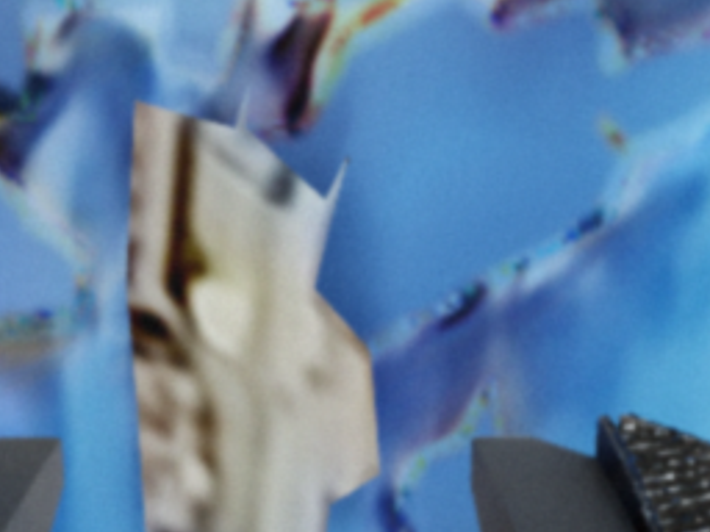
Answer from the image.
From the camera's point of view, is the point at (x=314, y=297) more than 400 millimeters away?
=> No
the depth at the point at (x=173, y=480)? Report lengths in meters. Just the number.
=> 0.210
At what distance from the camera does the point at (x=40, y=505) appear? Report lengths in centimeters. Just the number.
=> 17.6
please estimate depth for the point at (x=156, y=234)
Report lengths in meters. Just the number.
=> 0.214
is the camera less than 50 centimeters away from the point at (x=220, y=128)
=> Yes
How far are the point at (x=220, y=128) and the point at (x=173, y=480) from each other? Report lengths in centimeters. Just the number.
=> 5.9
